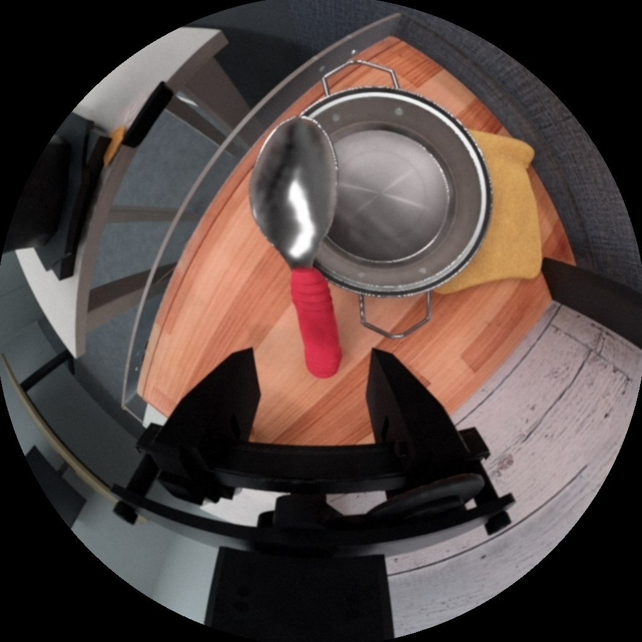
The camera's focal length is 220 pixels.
Taking the spoon at (306, 211) as the closer one, how much farther is the metal pot at (392, 166)?
Answer:
2.1 centimetres
Now determine: pixel (436, 540) or pixel (113, 321), which is farther from the camera?
Answer:
pixel (113, 321)
What's the camera depth reading for pixel (264, 73)?
Answer:
20.1 centimetres
How long would a straight line from the metal pot at (392, 166) to the spoon at (306, 211) be?
Answer:
6.5 centimetres
Who's closer to the camera, pixel (118, 364) or pixel (301, 477)?
Answer:
pixel (301, 477)
Where along the depth axis is pixel (148, 480), counting from the camera?
Answer:
3.6 centimetres
what is distance between pixel (148, 480) and pixel (264, 73)
Answer:
49.2 centimetres
